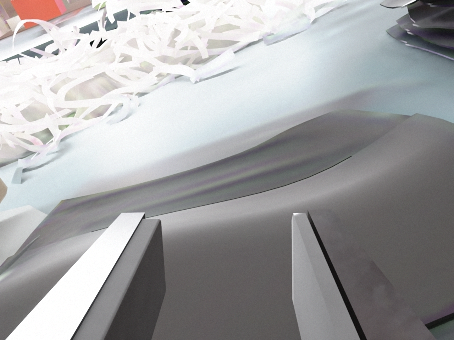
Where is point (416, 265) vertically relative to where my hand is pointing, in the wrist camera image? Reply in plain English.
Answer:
It's 0.055 m down.
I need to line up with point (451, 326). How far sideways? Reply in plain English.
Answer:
Estimate: 0.081 m to the right.
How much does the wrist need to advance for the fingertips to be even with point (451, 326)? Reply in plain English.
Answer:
0.074 m.
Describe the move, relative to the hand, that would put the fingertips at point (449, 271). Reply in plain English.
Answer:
Travel 0.090 m to the right, 0.053 m down and 0.098 m forward.
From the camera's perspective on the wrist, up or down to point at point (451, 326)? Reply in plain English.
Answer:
Move the hand down.
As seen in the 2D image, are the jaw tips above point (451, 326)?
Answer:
Yes.
